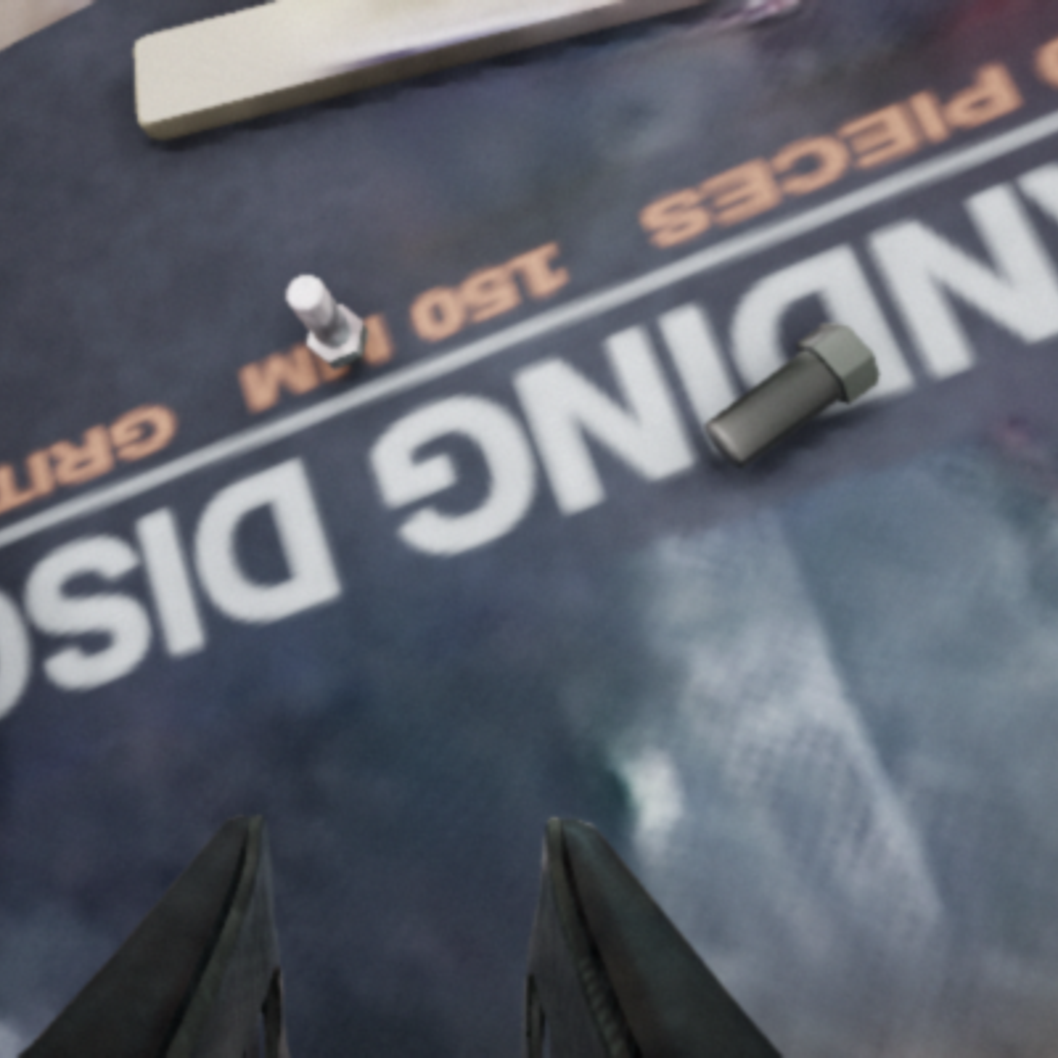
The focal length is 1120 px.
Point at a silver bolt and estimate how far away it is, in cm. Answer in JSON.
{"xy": [342, 334], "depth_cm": 17.8}
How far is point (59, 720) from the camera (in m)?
0.186
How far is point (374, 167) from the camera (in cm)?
19.3
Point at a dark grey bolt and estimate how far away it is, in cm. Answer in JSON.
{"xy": [834, 363], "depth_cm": 15.8}
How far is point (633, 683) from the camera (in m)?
0.166
